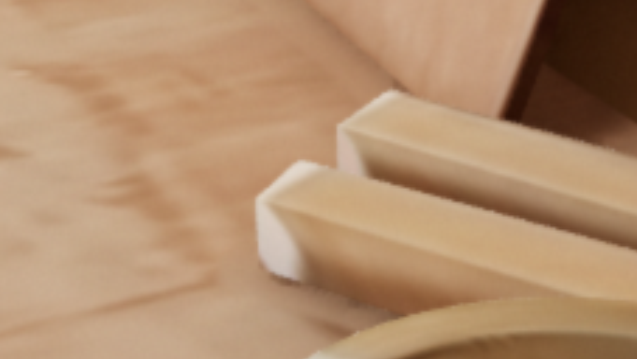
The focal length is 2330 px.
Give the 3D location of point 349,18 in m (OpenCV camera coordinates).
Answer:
(0.007, -0.039, 0.562)

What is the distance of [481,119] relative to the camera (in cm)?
47.8

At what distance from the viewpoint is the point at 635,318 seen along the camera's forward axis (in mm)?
386

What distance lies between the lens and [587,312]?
388 mm

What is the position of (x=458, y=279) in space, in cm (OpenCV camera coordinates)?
(2.5, 1.8, 42.4)

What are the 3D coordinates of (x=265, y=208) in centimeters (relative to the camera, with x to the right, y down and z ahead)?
(-1.0, 0.6, 44.8)

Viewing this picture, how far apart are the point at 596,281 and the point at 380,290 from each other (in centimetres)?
4.5

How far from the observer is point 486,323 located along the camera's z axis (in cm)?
38.6

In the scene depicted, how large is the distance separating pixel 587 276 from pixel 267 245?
0.224ft

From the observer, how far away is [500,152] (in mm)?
463

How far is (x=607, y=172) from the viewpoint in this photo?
0.453 meters

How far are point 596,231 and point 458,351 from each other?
2.84 inches

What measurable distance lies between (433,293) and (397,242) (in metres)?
0.011

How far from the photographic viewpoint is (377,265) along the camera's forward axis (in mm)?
435

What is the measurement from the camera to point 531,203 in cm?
45.2

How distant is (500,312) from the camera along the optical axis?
0.389 meters
